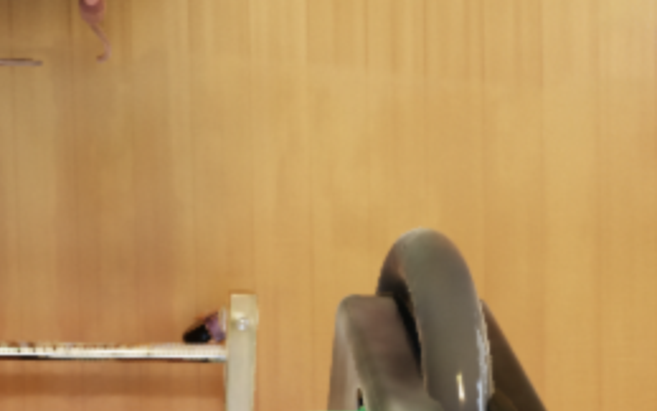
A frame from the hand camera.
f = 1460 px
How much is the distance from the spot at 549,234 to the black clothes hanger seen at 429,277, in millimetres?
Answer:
Approximately 1330 mm.
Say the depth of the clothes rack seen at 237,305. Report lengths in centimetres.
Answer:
129.9 cm, roughly.
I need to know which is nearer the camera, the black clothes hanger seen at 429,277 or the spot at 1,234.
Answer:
The black clothes hanger seen at 429,277 is nearer the lens.
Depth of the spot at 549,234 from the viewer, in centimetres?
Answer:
Its depth is about 146.4 cm.
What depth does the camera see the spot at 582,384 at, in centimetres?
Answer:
Approximately 147.6 cm.
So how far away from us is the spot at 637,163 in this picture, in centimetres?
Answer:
Around 147.4 cm.
